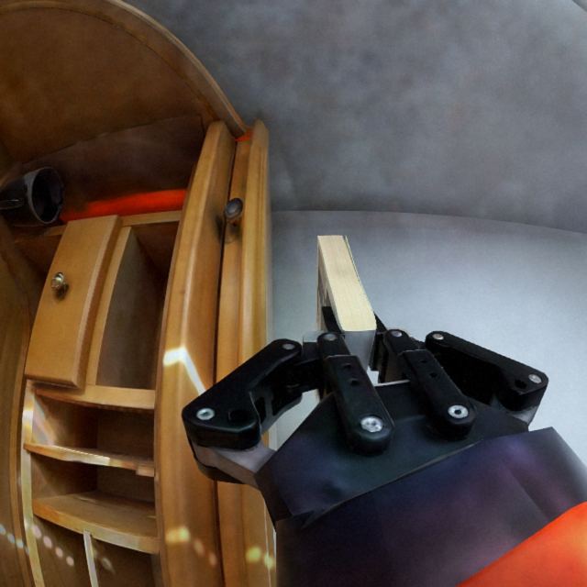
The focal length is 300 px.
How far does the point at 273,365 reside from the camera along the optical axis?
103 mm

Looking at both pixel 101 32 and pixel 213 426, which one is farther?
pixel 101 32

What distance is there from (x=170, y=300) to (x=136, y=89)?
275mm

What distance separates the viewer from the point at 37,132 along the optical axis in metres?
0.269

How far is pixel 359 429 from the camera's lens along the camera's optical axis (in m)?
0.066

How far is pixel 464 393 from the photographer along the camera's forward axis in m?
0.106

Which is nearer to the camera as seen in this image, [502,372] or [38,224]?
[502,372]

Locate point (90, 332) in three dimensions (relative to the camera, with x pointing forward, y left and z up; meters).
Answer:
(0.250, 0.206, -0.040)

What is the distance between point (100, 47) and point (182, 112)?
0.142m

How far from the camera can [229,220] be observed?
0.256 metres

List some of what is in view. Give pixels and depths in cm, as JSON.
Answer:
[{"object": "book", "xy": [359, 327], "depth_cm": 13.1}, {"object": "black cup", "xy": [19, 198], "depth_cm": 25.9}, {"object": "small drawer", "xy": [68, 277], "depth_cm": 26.3}]

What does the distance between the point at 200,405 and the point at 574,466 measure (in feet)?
0.301

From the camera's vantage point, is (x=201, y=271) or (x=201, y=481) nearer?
(x=201, y=481)

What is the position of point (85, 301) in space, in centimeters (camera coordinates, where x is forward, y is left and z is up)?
(25.2, 21.3, -0.8)

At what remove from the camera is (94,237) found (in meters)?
0.287

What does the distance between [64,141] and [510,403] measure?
52.9 cm

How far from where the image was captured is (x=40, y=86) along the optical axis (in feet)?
0.695

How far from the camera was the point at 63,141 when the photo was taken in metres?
0.298
